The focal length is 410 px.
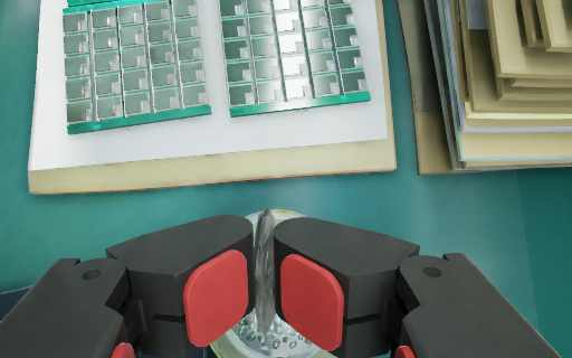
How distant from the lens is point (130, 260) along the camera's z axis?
5.86 inches

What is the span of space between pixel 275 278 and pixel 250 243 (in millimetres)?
18

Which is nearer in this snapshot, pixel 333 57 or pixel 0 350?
pixel 0 350

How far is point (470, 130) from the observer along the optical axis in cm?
25.4

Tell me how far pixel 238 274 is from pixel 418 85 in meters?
0.217

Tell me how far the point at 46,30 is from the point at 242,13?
0.152 meters

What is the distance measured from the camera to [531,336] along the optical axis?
11.0 centimetres

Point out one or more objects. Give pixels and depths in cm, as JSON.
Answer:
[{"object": "white paper sheet", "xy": [239, 130], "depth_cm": 29.9}, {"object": "panel", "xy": [353, 92], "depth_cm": 30.1}]

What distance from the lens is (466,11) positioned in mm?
229

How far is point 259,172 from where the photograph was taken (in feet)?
0.963

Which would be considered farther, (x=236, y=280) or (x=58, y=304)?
(x=236, y=280)

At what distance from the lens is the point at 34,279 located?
28.1 cm

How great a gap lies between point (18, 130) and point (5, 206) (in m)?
0.057

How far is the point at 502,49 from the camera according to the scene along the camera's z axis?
0.598 feet

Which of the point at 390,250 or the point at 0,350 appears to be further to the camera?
the point at 390,250

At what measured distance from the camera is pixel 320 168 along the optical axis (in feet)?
0.966

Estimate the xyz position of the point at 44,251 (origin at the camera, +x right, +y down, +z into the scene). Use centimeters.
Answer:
(-16.8, 5.0, 28.5)

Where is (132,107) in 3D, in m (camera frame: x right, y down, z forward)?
(-0.111, -0.051, 0.296)
